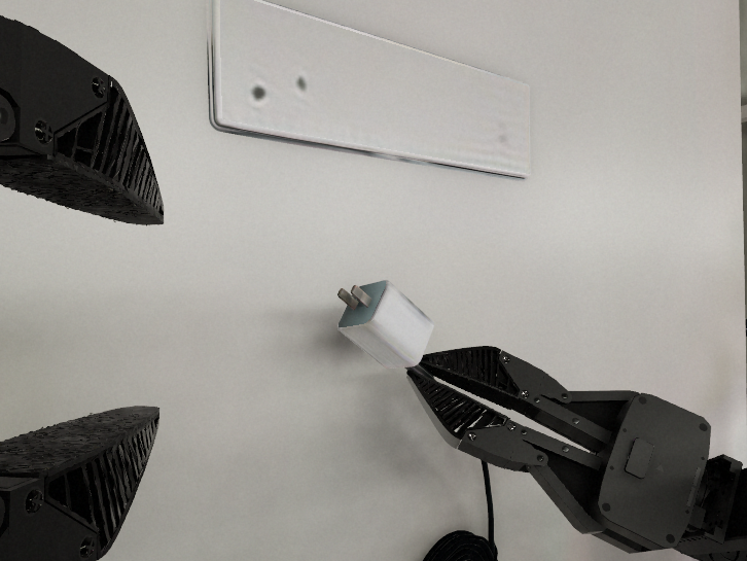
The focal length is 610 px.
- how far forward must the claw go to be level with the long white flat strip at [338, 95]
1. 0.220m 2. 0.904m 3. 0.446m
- 1
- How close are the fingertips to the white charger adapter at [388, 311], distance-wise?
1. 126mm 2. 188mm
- 2
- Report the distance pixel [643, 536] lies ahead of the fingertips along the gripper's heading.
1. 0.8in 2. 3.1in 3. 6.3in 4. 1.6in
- 3
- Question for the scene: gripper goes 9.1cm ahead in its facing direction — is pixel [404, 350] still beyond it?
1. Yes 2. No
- 1
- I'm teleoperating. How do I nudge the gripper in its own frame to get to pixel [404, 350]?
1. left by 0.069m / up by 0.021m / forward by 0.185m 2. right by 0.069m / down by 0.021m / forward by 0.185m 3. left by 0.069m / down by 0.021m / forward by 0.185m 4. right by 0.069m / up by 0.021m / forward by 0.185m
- 2
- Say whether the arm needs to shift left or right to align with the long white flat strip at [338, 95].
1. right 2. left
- 1
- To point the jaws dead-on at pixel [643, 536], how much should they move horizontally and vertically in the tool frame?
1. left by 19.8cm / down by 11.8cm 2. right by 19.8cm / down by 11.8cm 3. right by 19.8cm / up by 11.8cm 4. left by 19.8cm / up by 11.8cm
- 2
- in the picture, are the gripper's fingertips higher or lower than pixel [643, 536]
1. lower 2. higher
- 2
